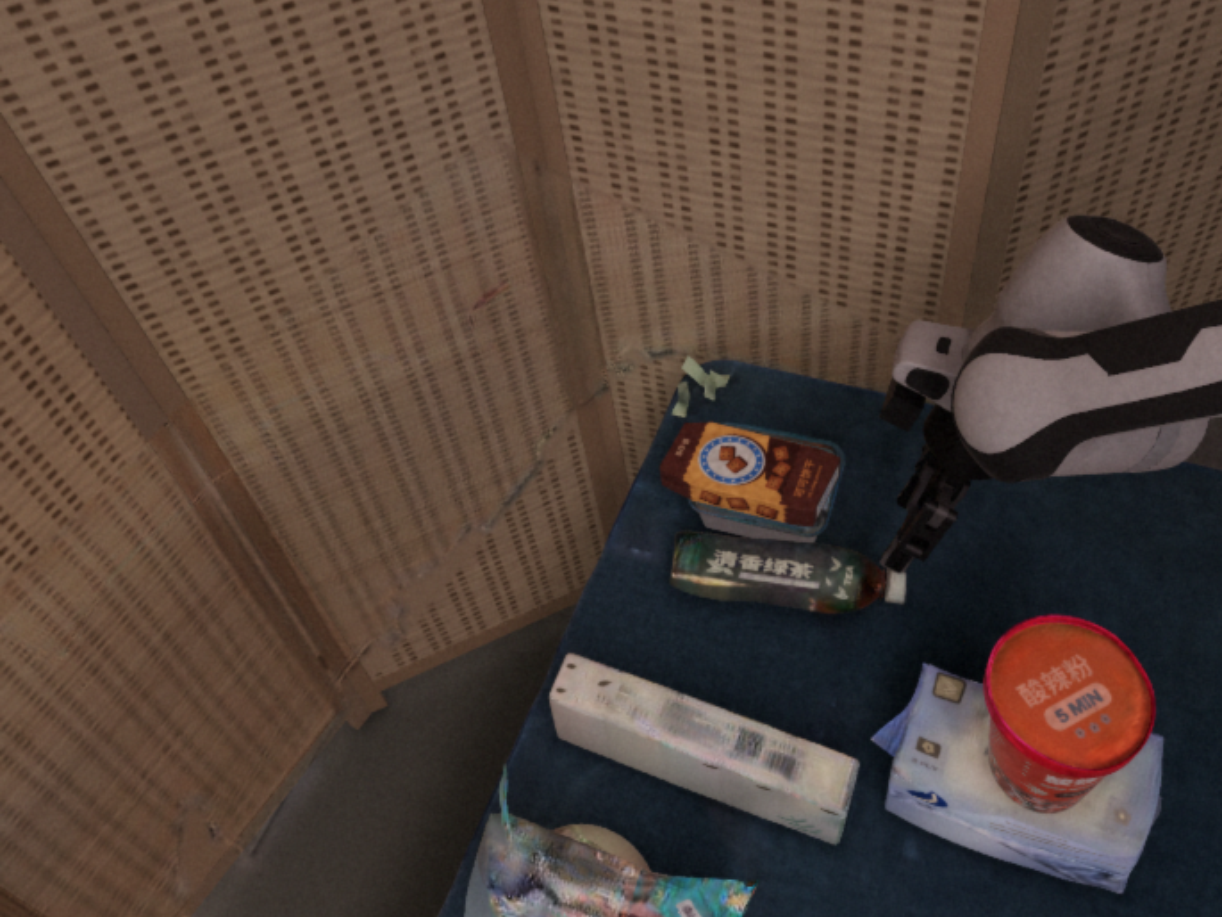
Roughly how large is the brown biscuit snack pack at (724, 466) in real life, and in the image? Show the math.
True size: about 16.5 cm
Opposite edges: (667, 452), (831, 493)
Size in the image = sqrt((831 - 667)^2 + (493 - 452)^2) = 169 px
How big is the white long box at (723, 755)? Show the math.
True size: about 26.6 cm
Opposite edges: (551, 691), (849, 802)
Size in the image = sqrt((849 - 551)^2 + (802 - 691)^2) = 318 px
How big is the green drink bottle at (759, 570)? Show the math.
True size: about 20.3 cm
Opposite edges: (672, 559), (886, 586)
Size in the image = sqrt((886 - 672)^2 + (586 - 559)^2) = 216 px
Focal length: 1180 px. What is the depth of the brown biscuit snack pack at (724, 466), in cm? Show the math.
Depth = focal length * true size / size in the image = 1180 * 16.5 / 169 = 115.2 cm
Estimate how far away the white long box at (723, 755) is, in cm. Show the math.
Depth = focal length * true size / size in the image = 1180 * 26.6 / 318 = 98.7 cm
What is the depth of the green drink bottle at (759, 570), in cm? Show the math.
Depth = focal length * true size / size in the image = 1180 * 20.3 / 216 = 110.9 cm
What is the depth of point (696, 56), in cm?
119.8
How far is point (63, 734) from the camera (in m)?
1.363
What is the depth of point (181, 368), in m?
1.315
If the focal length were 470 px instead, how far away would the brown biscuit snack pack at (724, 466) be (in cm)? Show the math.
Depth = focal length * true size / size in the image = 470 * 16.5 / 169 = 45.9 cm
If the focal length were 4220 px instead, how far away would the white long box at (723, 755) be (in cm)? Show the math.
Depth = focal length * true size / size in the image = 4220 * 26.6 / 318 = 353.0 cm
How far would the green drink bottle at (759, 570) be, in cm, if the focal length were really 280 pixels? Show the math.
Depth = focal length * true size / size in the image = 280 * 20.3 / 216 = 26.3 cm
